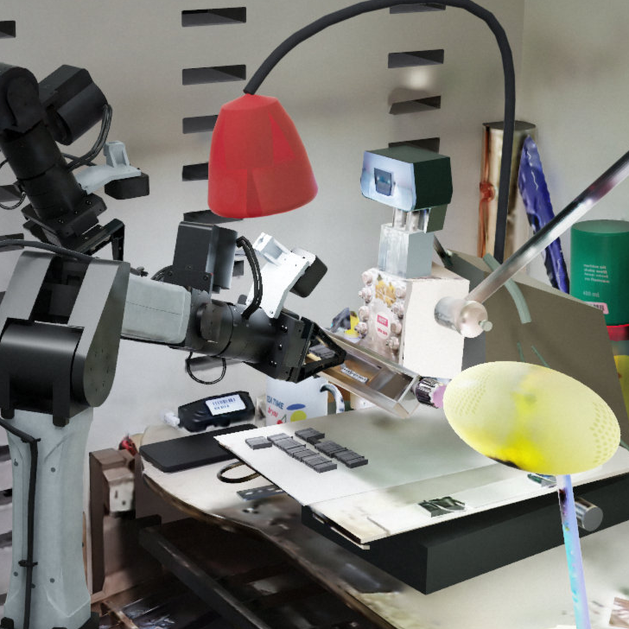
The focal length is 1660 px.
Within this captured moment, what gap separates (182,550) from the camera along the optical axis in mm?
2138

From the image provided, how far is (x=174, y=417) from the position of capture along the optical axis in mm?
2211

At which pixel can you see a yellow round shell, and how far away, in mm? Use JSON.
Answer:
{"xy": [549, 424], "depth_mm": 1455}

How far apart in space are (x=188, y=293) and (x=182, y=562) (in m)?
0.613

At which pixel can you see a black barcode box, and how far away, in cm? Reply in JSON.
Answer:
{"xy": [221, 415], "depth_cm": 219.7}

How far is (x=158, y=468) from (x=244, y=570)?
0.550 ft

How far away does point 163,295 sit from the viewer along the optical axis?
1.510 meters

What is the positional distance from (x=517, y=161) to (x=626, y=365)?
1.194 feet

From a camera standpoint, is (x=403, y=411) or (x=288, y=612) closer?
(x=403, y=411)

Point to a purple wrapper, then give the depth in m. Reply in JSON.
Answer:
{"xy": [531, 169], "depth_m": 2.316}

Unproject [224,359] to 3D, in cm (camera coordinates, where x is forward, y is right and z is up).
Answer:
(170.7, -9.3, -4.7)

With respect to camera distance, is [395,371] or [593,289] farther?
[593,289]

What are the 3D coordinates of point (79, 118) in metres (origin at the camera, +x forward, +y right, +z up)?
(1.821, -0.258, 0.215)

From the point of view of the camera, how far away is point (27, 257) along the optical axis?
4.533ft

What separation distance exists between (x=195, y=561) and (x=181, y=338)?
2.082ft

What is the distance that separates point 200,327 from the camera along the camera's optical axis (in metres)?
1.572

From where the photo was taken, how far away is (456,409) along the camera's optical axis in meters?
1.513

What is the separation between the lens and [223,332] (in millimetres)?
1656

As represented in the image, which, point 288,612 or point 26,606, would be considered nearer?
point 26,606

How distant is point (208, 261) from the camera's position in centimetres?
163.2
